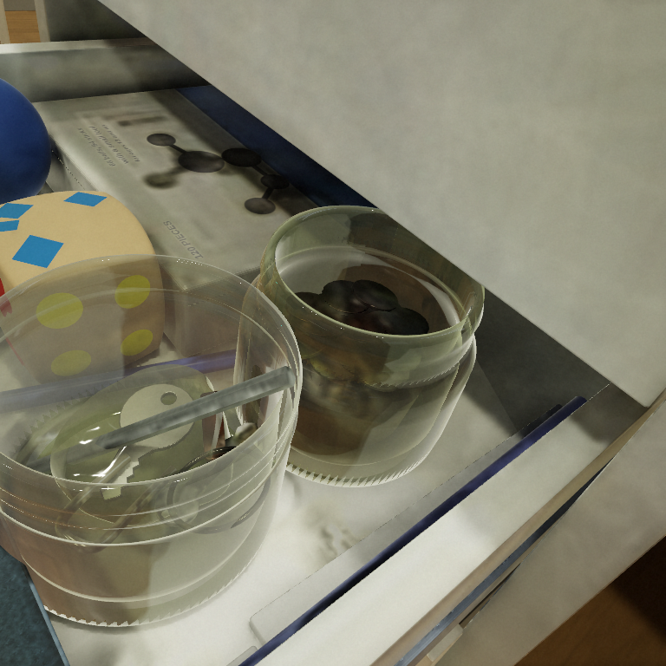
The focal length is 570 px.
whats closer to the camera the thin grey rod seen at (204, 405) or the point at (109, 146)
the thin grey rod seen at (204, 405)
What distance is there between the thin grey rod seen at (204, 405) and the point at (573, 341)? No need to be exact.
9 cm
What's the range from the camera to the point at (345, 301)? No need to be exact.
21 cm
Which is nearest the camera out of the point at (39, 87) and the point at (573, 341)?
the point at (573, 341)
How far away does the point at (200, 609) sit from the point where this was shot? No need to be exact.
16 cm
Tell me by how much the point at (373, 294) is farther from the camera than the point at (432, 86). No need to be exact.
9 cm
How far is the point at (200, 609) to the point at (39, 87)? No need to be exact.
27 cm
